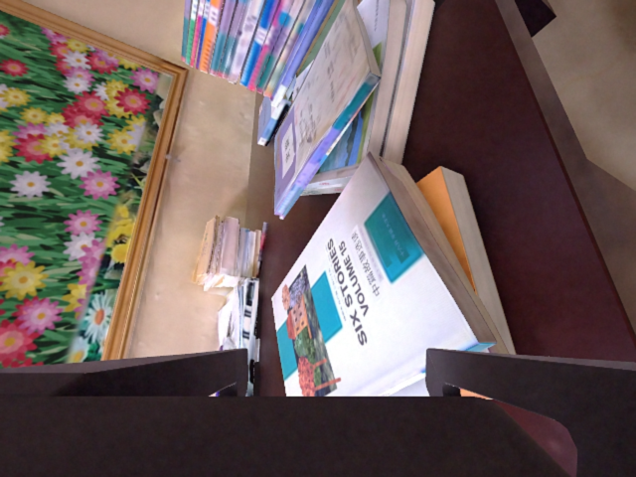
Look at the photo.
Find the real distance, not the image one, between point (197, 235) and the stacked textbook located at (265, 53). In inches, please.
About 21.8 in
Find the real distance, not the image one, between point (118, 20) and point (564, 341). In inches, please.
About 56.1 in
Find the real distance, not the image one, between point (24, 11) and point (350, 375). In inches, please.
About 51.2 in
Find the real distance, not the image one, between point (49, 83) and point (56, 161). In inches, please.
About 9.8 in
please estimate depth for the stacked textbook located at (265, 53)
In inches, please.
About 19.2 in
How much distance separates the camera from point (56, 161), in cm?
About 75.0 cm
